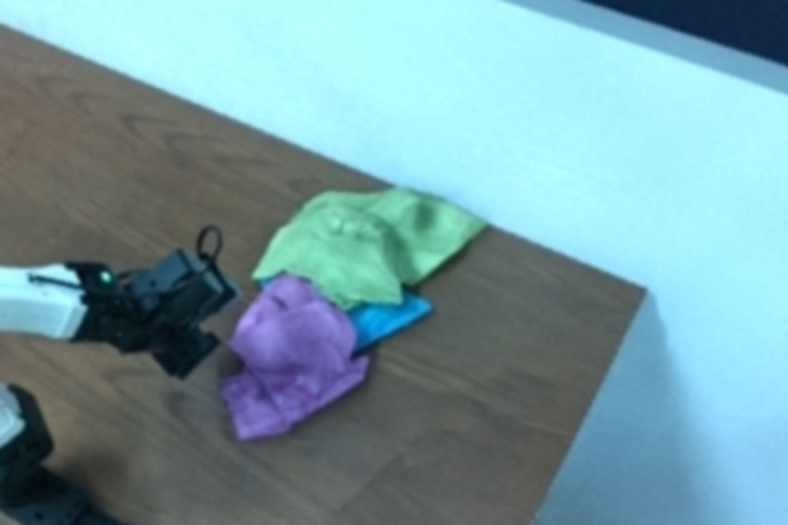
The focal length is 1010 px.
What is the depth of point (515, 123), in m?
1.445
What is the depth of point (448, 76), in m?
1.457
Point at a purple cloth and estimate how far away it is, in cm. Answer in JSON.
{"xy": [300, 373], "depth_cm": 133.5}
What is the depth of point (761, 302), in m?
1.402
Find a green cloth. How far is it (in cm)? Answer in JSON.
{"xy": [399, 235], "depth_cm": 150.2}
